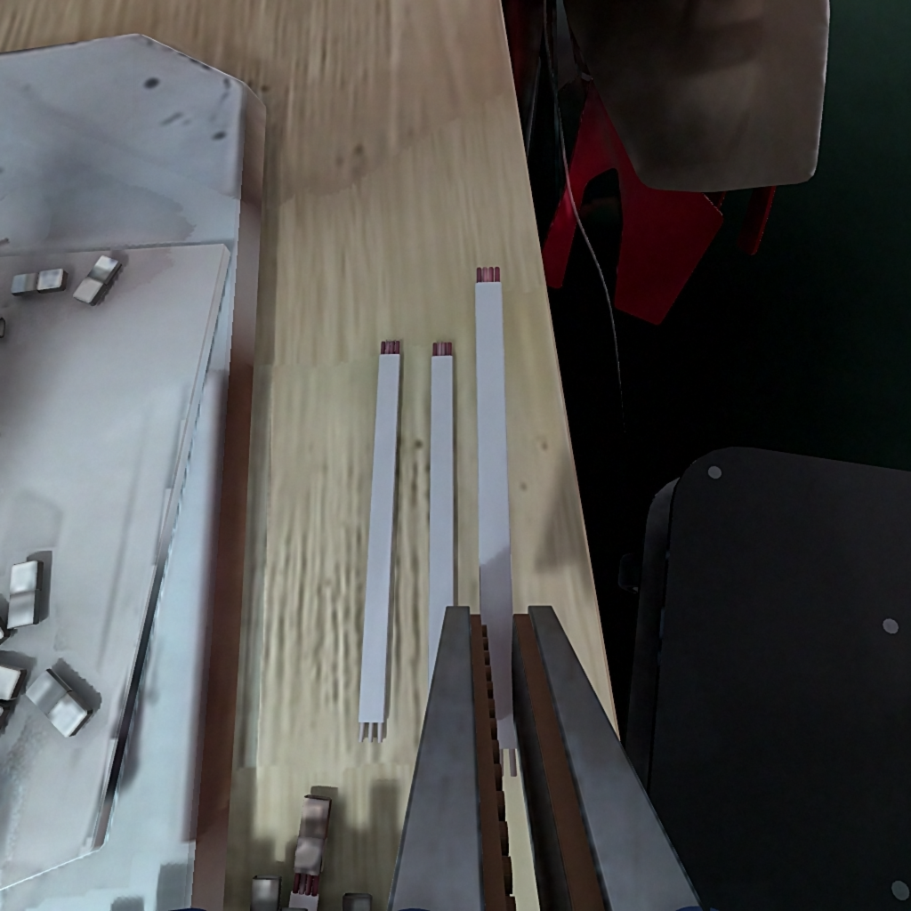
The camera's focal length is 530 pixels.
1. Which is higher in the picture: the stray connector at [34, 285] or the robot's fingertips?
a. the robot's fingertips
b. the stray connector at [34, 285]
b
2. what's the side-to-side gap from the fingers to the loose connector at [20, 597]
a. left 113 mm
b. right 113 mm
a
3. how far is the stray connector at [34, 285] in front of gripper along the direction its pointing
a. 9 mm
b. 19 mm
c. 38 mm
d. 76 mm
d
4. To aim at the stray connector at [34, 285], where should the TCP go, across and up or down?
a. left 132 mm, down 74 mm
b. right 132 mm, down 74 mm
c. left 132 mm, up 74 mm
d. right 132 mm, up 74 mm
c
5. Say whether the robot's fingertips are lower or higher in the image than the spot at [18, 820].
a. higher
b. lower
a
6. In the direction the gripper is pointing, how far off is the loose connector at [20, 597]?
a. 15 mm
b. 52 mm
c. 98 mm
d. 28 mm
d
